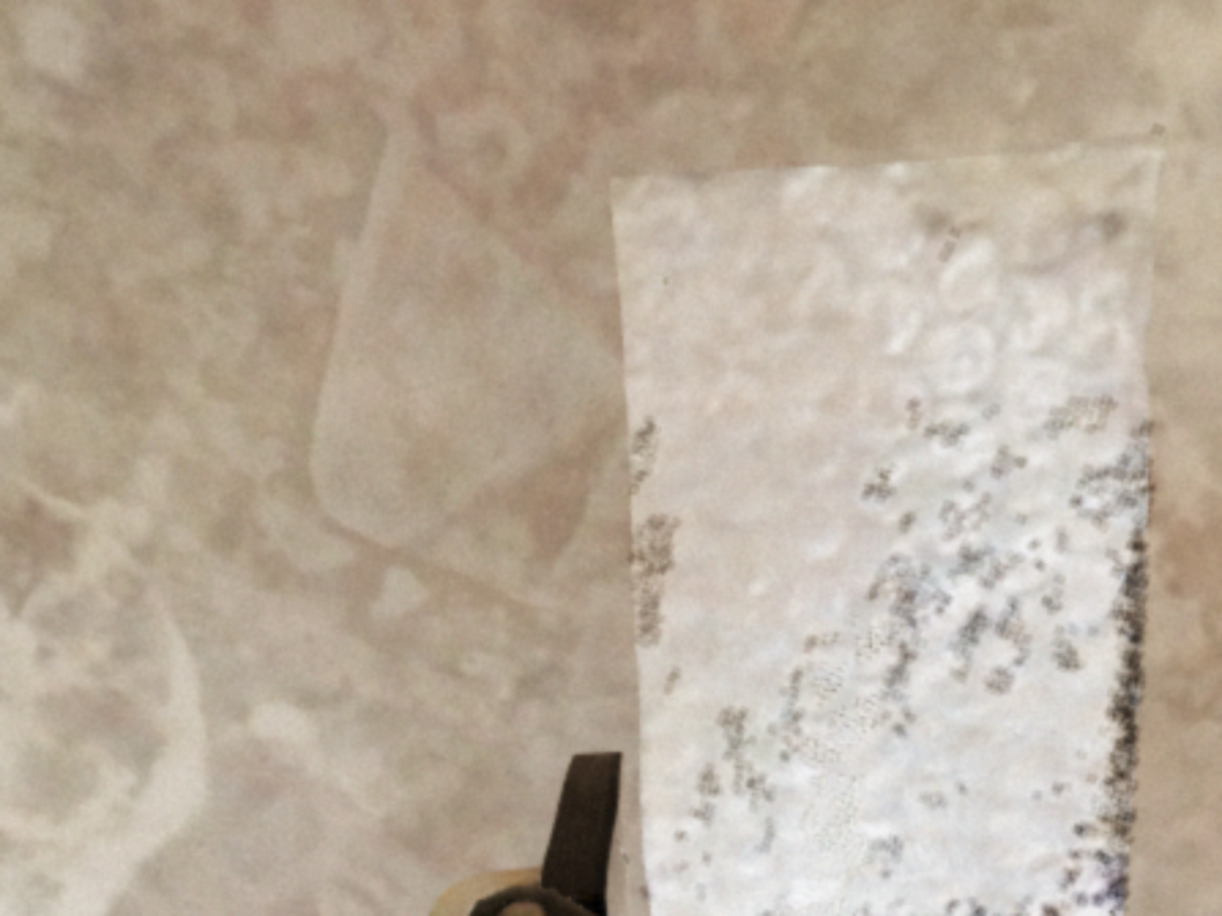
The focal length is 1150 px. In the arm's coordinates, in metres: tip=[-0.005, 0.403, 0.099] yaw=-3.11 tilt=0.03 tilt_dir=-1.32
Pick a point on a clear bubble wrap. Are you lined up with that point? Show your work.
Clear bubble wrap: at (980, 660)
Spot straight below the gripper: (914, 730)
Gap right in the picture ≈ 0.010 m
Gap up in the picture ≈ 0.011 m
Picture right, in the arm's axes = (cos(yaw), sin(yaw)) = (cos(-3.11), sin(-3.11)) = (-1.000, -0.032)
Picture up, in the arm's axes = (-sin(yaw), cos(yaw)) = (0.032, -1.000)
Move = gap right × picture right + gap up × picture up = 0.010 × (-1.000, -0.032) + 0.011 × (0.032, -1.000) = (-0.010, -0.011) m
Target = tip + move = (-0.005, 0.403) + (-0.010, -0.011) = (-0.015, 0.392) m
Distance to move = √((-0.010)² + (-0.011)²) = 0.015 m
Lined up (within 0.02 m)? 0.015 < 0.02, so yes
